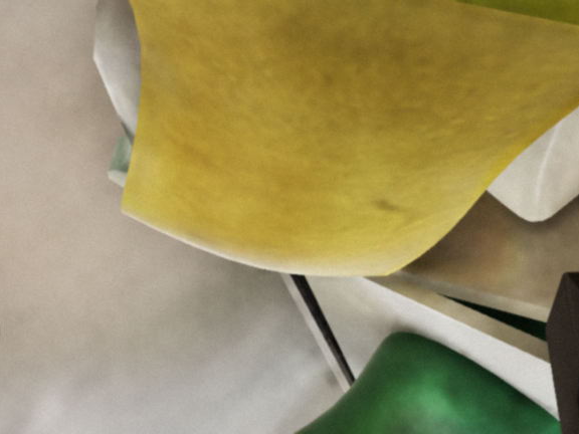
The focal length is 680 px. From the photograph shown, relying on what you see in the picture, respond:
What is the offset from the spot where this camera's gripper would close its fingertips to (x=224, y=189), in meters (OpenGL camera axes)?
(-0.010, 0.018, -0.024)

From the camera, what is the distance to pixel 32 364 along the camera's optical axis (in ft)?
0.684

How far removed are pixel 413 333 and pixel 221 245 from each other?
72mm

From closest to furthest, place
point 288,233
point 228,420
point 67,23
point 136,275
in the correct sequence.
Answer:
point 288,233
point 67,23
point 136,275
point 228,420

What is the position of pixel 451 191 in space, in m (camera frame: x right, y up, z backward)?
(0.031, 0.005, -0.131)

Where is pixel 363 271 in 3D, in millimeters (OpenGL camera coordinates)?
(19, -14, -174)

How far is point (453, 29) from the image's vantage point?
8.8 centimetres

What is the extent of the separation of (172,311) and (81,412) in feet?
0.145

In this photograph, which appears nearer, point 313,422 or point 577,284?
point 577,284

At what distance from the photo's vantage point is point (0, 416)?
212 mm

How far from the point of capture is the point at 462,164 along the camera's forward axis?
0.401ft

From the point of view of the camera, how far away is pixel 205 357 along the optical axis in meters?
0.243

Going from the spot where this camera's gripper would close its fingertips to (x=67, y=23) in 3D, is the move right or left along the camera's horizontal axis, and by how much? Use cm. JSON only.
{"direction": "left", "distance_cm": 5.1}

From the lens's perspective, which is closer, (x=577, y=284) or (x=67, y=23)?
(x=577, y=284)

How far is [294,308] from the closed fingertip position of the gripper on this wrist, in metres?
0.147

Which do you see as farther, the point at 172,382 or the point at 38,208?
the point at 172,382

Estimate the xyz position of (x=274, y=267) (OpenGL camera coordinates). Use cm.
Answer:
(-0.4, -1.2, -16.8)

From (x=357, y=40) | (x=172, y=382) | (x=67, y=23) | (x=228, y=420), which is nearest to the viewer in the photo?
(x=357, y=40)

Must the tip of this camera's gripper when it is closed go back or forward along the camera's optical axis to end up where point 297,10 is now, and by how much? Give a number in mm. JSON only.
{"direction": "back", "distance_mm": 18}

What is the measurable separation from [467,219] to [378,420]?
5.9cm

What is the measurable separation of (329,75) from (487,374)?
11.0 cm

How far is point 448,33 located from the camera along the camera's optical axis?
89 mm

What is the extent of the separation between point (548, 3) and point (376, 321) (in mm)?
136

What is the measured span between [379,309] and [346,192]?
0.260 feet

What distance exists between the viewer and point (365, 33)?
9.2cm

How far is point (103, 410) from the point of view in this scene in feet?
0.757

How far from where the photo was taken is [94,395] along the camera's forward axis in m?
0.226
